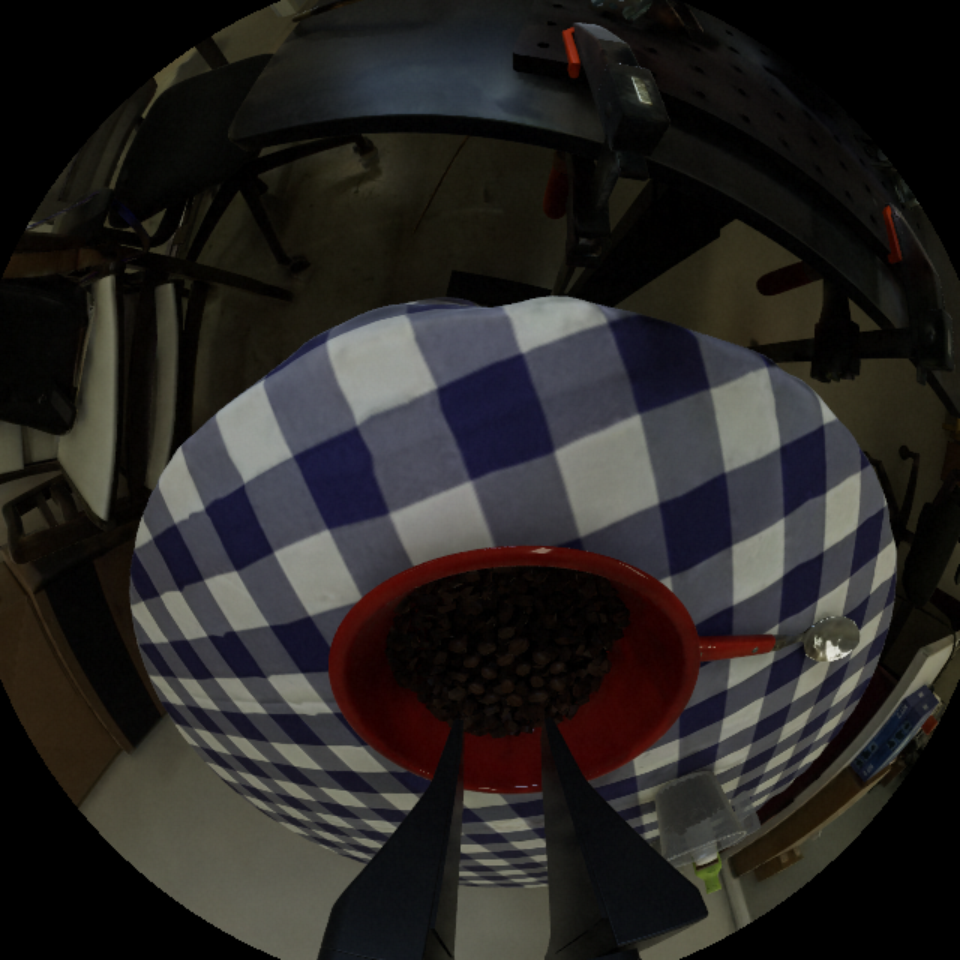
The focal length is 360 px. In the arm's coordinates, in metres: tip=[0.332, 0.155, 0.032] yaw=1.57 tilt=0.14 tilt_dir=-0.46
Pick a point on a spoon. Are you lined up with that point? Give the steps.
Spoon: pixel (845, 632)
Where the gripper would land: (504, 616)
Offset right in the picture: about 0.278 m
Offset up in the picture: about -0.052 m
Picture right, in the arm's axes = (cos(yaw), sin(yaw)) = (cos(1.57), sin(1.57)) = (0.001, 1.000)
Picture up, in the arm's axes = (-sin(yaw), cos(yaw)) = (-1.000, 0.001)
Move = offset right * picture right + offset up * picture up = 0.278 * (0.001, 1.000) + (-0.052) * (-1.000, 0.001) = (0.052, 0.278) m
Target = tip + move = (0.332, 0.155) + (0.052, 0.278) = (0.384, 0.433) m
Distance to move = sqrt(0.052^2 + 0.278^2) = 0.283 m
Lined up (within 0.02 m)? 0.283 >= 0.02, so no
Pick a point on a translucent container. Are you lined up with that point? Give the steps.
Translucent container: pixel (683, 806)
Where the gripper would land: (504, 616)
Offset right in the picture: about 0.175 m
Offset up in the picture: about -0.230 m
Picture right, in the arm's axes = (cos(yaw), sin(yaw)) = (cos(1.57), sin(1.57)) = (0.001, 1.000)
Picture up, in the arm's axes = (-sin(yaw), cos(yaw)) = (-1.000, 0.001)
Move = offset right * picture right + offset up * picture up = 0.175 * (0.001, 1.000) + (-0.230) * (-1.000, 0.001) = (0.230, 0.175) m
Target = tip + move = (0.332, 0.155) + (0.230, 0.175) = (0.562, 0.330) m
Distance to move = sqrt(0.230^2 + 0.175^2) = 0.289 m
Lined up (within 0.02 m)? 0.289 >= 0.02, so no
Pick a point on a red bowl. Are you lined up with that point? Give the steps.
Red bowl: pixel (639, 711)
Where the gripper would land: (504, 616)
Offset right in the picture: about 0.073 m
Offset up in the picture: about -0.049 m
Picture right, in the arm's axes = (cos(yaw), sin(yaw)) = (cos(1.57), sin(1.57)) = (0.001, 1.000)
Picture up, in the arm's axes = (-sin(yaw), cos(yaw)) = (-1.000, 0.001)
Move = offset right * picture right + offset up * picture up = 0.073 * (0.001, 1.000) + (-0.049) * (-1.000, 0.001) = (0.049, 0.073) m
Target = tip + move = (0.332, 0.155) + (0.049, 0.073) = (0.381, 0.228) m
Distance to move = sqrt(0.049^2 + 0.073^2) = 0.088 m
Lined up (within 0.02 m)? 0.088 >= 0.02, so no
